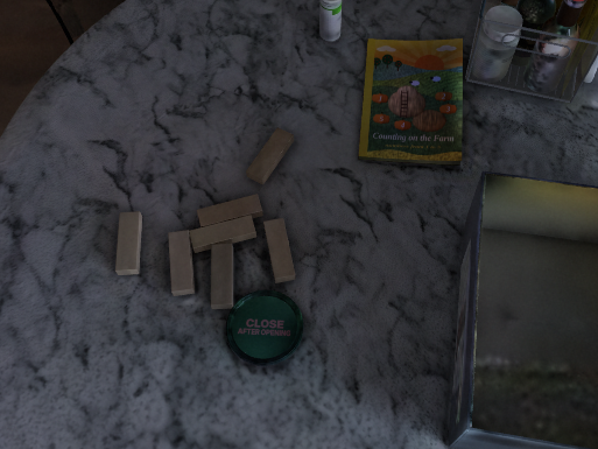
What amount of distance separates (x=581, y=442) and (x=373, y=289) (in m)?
0.273

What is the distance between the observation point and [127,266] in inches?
33.50

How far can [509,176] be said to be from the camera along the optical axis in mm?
769

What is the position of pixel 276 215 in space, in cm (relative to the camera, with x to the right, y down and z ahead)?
(-2.7, -1.1, 89.0)

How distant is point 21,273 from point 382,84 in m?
0.504

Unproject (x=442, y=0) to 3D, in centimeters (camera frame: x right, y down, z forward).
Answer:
(20.7, -32.3, 103.3)

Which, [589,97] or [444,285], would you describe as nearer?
[444,285]

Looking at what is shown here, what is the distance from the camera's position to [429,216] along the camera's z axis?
883 mm

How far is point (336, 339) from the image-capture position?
2.691ft

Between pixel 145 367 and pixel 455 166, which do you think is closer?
pixel 145 367

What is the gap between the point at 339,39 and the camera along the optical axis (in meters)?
1.007

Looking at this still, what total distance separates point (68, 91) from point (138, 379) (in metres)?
0.406

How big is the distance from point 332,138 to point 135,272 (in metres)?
0.296

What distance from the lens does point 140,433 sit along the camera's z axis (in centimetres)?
78.4

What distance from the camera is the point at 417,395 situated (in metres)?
0.790

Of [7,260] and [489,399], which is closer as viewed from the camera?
[489,399]

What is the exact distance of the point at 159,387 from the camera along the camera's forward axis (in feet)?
2.638
